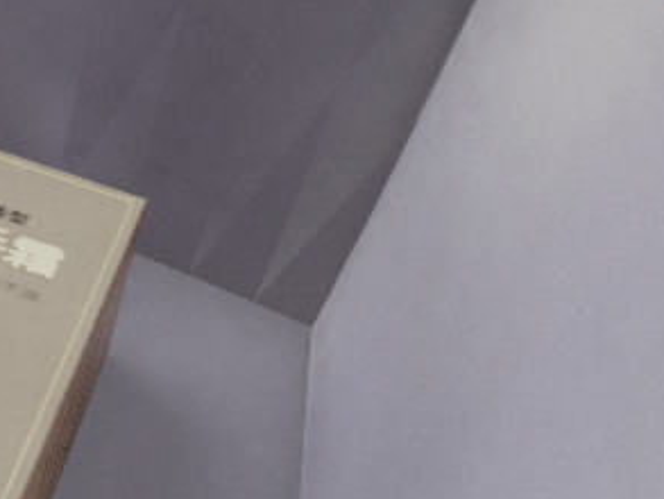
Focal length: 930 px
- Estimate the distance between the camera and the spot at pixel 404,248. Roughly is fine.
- 19 cm
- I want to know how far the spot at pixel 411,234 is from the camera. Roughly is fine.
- 19 cm
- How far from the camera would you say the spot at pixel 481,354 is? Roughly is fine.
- 14 cm
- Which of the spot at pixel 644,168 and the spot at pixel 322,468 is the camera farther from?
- the spot at pixel 322,468
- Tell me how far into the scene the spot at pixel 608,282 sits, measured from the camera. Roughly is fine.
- 12 cm
